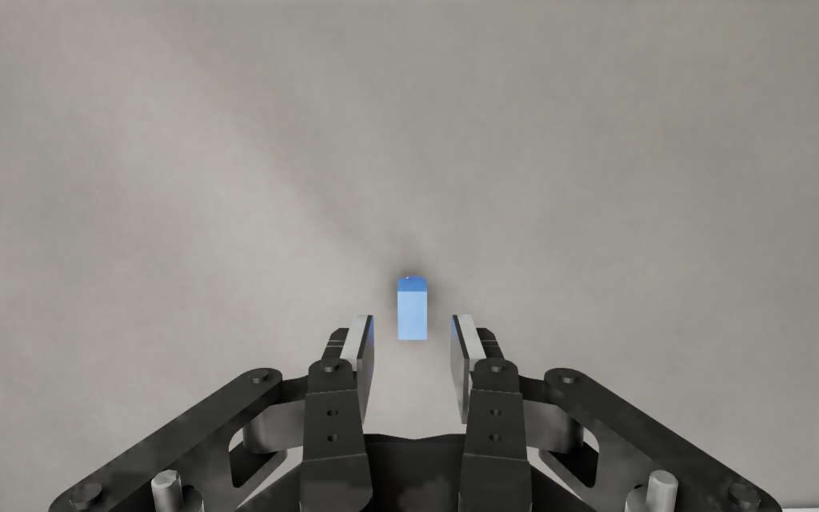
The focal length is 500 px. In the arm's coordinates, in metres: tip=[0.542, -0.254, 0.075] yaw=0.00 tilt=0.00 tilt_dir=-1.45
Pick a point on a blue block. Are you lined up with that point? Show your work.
Blue block: at (408, 324)
Spot straight below the gripper: (412, 317)
Offset right in the picture ≈ -0.001 m
Offset up in the picture ≈ -0.003 m
Picture right, in the arm's axes = (cos(yaw), sin(yaw)) = (cos(0.00), sin(0.00)) = (1.000, 0.000)
Picture up, in the arm's axes = (-sin(yaw), cos(yaw)) = (0.000, 1.000)
Move = offset right × picture right + offset up × picture up = -0.001 × (1.000, 0.000) + (-0.003) × (0.000, 1.000) = (-0.001, -0.003) m
New position = tip + move = (0.542, -0.254) + (-0.001, -0.003) = (0.541, -0.257) m
Length of the move = √((-0.001)² + (-0.003)²) = 0.003 m
Lined up (within 0.02 m)? 0.003 < 0.02, so yes
